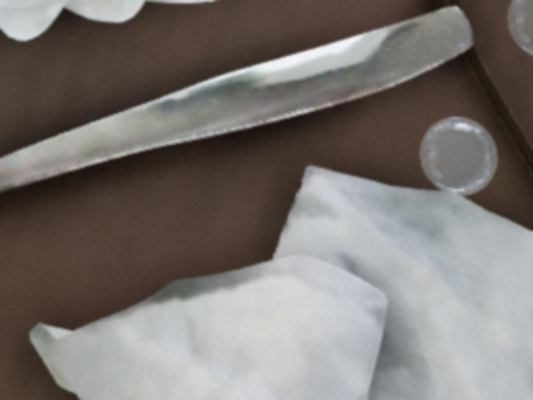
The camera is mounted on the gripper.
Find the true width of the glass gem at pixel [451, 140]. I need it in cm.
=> The glass gem at pixel [451, 140]: about 1.8 centimeters.
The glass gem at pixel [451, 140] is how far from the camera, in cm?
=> Depth: 28.8 centimeters.
